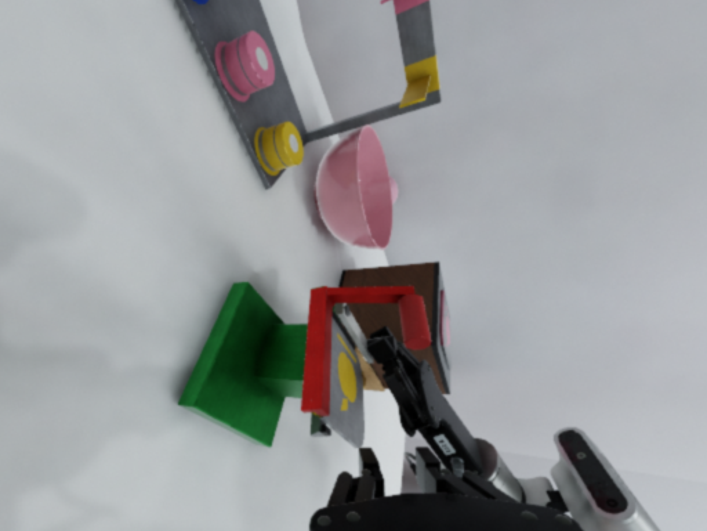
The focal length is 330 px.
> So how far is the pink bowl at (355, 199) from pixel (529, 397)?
105.6cm
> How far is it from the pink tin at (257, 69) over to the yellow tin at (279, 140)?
5.3cm
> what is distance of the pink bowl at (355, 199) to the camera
35.6cm
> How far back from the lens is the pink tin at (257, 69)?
25.9cm
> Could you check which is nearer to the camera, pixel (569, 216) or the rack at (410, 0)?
the rack at (410, 0)
